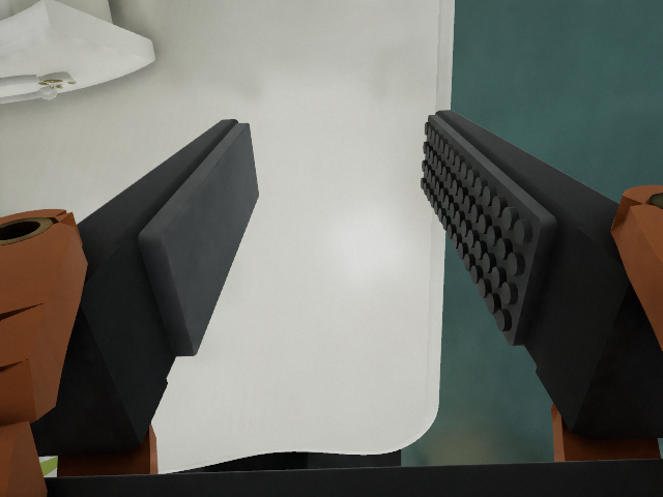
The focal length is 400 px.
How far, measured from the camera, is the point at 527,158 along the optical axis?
6.6cm

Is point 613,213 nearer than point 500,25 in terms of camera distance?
Yes

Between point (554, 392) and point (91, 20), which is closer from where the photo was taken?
point (554, 392)

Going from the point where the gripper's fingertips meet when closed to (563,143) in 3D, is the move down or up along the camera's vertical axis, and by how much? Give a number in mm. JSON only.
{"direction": "up", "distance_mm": 216}

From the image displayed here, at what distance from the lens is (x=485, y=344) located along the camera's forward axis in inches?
43.23

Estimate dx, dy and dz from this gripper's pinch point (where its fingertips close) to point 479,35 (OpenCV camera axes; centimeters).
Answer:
(31.0, -42.5, 74.7)

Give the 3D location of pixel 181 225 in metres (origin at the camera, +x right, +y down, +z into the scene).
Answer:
(-0.020, -0.003, 0.055)

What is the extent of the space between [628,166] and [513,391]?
2.159ft

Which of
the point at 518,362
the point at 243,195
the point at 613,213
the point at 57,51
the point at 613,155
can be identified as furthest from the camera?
the point at 518,362

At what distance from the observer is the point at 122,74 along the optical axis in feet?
0.550

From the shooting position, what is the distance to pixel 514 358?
1.114 metres

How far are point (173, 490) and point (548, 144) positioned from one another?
3.513 feet

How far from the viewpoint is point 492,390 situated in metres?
1.147

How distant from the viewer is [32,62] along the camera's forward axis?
0.120 m

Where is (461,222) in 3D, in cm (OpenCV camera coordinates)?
(2.5, -0.5, 7.6)

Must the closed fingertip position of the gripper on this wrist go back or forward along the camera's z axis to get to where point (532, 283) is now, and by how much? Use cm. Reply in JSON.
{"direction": "back", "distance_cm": 5.7}

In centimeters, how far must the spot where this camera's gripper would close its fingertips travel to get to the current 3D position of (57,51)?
8.9

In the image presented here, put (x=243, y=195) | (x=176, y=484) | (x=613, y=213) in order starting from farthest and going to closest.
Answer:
(x=243, y=195), (x=613, y=213), (x=176, y=484)

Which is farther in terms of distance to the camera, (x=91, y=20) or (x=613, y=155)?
(x=613, y=155)

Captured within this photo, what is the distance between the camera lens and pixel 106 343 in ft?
0.136

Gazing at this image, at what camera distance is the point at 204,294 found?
64 millimetres

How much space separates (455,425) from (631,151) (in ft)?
2.785

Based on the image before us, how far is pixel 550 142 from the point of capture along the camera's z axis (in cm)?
92.9

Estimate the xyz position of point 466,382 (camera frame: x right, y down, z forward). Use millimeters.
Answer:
(380, 377, 1137)

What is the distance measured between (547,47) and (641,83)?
23.2 centimetres

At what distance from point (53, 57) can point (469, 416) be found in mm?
1282
